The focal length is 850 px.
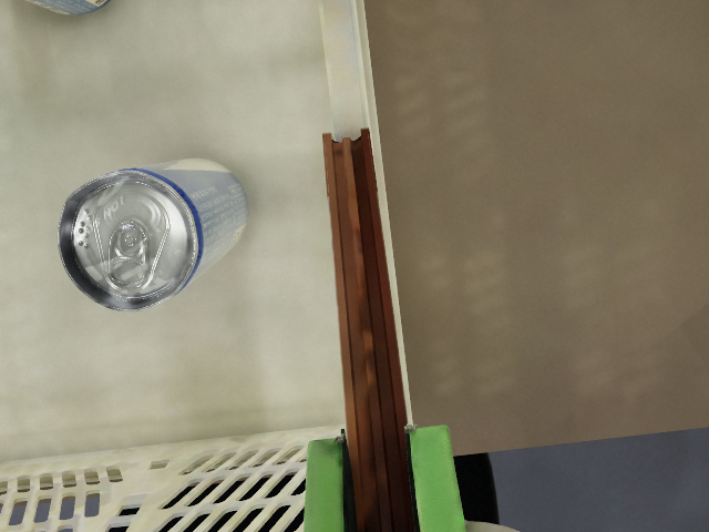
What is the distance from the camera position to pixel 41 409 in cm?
45.4

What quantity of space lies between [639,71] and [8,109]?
0.321 meters

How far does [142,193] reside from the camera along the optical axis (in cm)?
30.7

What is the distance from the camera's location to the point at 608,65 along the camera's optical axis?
0.430 m

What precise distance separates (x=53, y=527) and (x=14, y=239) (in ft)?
0.506

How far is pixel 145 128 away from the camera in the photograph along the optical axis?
43.1cm

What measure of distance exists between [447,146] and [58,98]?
0.199 m

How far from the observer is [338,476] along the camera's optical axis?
0.148m

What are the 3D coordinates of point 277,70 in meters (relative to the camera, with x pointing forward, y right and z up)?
(0.425, -0.039, 0.098)

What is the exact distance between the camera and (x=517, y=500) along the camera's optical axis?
54.92 inches

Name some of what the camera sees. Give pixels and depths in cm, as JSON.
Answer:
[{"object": "can", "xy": [113, 242], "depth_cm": 30.8}]

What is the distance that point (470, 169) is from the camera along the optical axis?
43.9 cm

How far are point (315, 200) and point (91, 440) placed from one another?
0.583 ft

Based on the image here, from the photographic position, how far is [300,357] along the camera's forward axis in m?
0.448

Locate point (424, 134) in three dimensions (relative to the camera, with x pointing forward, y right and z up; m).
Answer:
(0.437, 0.036, 0.068)

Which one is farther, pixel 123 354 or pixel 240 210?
pixel 123 354

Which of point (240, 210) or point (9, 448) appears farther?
point (9, 448)
